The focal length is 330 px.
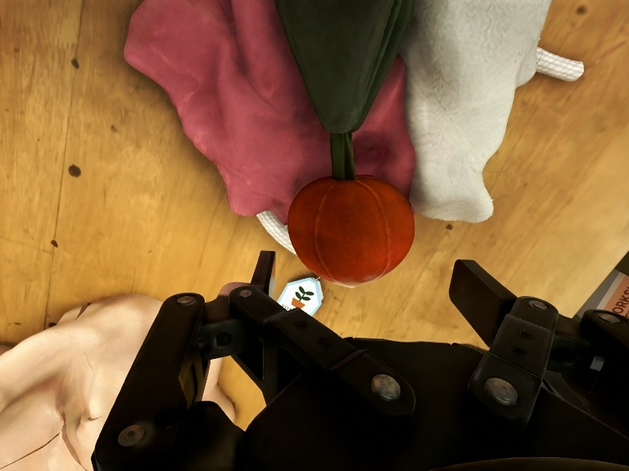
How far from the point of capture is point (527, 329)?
0.316 feet

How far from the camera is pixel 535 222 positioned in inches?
10.95

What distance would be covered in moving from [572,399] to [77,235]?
125.9 cm

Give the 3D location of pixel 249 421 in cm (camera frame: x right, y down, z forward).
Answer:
(-7.1, 20.1, 35.2)

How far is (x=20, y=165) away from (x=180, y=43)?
16.3 centimetres

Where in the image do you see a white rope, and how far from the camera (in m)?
(557, 62), 0.224 m

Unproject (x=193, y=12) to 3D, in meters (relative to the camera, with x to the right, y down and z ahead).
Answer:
(-0.075, -0.137, 0.198)

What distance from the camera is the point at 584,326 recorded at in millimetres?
114

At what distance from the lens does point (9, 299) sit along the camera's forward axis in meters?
0.285

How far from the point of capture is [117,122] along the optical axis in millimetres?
234

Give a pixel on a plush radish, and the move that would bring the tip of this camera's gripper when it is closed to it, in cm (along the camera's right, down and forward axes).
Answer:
(336, 60), offset (-1.2, -10.0, -1.0)

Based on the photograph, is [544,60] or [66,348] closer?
[544,60]

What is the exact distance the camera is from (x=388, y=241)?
192 mm

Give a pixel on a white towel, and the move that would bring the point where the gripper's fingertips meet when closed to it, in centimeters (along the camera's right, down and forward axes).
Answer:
(450, 53), offset (4.4, -10.3, -0.7)

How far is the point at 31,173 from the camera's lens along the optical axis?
0.244 meters

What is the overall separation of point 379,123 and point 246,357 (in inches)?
6.15

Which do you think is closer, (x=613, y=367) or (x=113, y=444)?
(x=113, y=444)

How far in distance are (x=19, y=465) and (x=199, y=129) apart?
0.265 meters

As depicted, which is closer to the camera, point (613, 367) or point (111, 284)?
point (613, 367)

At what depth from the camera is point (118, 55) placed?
8.58 inches
